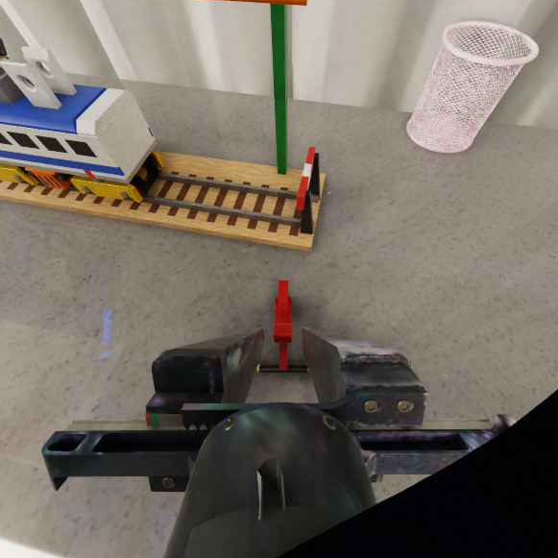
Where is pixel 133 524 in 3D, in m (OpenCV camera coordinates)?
(-0.092, 0.155, 0.165)

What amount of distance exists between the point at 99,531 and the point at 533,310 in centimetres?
36.6

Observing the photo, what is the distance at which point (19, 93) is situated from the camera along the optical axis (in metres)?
0.212

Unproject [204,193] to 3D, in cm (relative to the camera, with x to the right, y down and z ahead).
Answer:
(-8.3, -9.6, 28.3)

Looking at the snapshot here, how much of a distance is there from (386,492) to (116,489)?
0.587 ft

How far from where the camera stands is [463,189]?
0.286 m

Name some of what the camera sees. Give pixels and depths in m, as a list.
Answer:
- orange block [51, 176]: 0.258 m
- track [235, 211]: 0.260 m
- roof [54, 112]: 0.202 m
- pantograph [284, 316]: 0.191 m
- pink mesh container [441, 131]: 0.332 m

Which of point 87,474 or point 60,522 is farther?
point 60,522

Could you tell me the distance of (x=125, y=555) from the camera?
0.522 feet

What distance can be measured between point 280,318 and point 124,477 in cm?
15.0

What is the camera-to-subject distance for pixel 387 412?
0.093m

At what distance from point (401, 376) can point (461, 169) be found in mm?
319

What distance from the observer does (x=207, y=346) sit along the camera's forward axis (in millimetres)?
112

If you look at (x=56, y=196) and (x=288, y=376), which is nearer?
(x=288, y=376)

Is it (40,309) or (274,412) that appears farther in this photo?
(40,309)

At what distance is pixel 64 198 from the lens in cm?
28.6

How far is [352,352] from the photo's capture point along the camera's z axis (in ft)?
0.339

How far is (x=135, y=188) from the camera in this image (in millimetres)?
255
